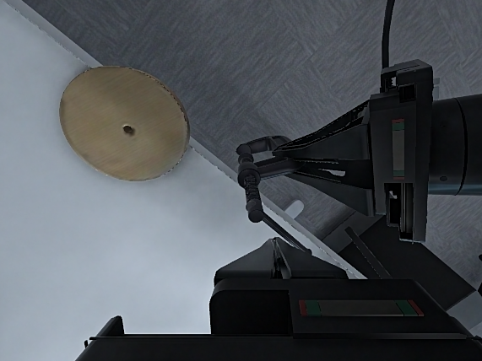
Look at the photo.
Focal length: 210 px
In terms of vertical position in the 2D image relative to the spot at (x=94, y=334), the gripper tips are further up.
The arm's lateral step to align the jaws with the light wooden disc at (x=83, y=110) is 14.3 cm left.
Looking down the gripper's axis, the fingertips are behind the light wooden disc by 2.8 cm.
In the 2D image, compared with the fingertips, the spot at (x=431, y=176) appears higher.
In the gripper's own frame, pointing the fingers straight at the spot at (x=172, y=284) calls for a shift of 11.8 cm left and 9.6 cm down.
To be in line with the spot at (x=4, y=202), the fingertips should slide 23.5 cm left.
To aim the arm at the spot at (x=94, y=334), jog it 21.7 cm left and 16.2 cm down.
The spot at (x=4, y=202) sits 18.6 cm from the camera.
